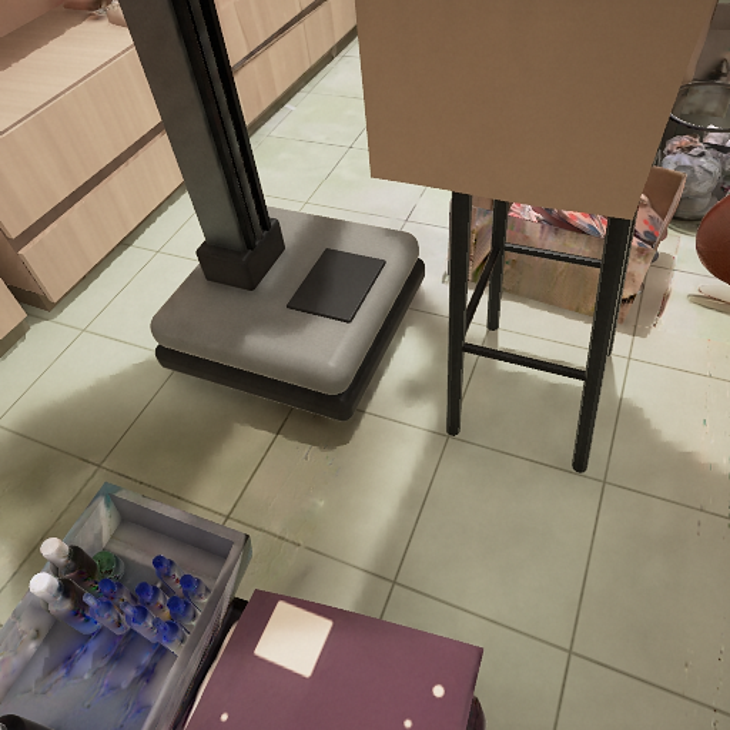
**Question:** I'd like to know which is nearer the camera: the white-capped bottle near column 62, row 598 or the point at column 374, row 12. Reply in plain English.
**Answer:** Between the white-capped bottle near column 62, row 598 and the point at column 374, row 12, the one more in the foreground is the point at column 374, row 12.

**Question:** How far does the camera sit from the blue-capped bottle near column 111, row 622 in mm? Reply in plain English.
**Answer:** The blue-capped bottle near column 111, row 622 lies at roughly 672 millimeters from the camera.

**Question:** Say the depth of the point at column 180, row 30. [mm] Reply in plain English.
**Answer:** The distance from the camera to the point at column 180, row 30 is 926 millimeters.

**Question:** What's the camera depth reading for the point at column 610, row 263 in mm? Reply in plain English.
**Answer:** The z-distance from the camera to the point at column 610, row 263 is 806 millimeters.

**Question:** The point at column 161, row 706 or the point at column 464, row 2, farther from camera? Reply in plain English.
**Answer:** Between the point at column 161, row 706 and the point at column 464, row 2, the object deeper in the scene is the point at column 161, row 706.

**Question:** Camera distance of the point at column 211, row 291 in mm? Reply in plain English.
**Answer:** Measured from the camera, the point at column 211, row 291 is 1308 millimeters away.

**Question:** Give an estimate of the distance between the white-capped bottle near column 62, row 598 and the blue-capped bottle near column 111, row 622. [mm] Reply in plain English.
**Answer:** The direct distance between the white-capped bottle near column 62, row 598 and the blue-capped bottle near column 111, row 622 works out to 64 millimeters.

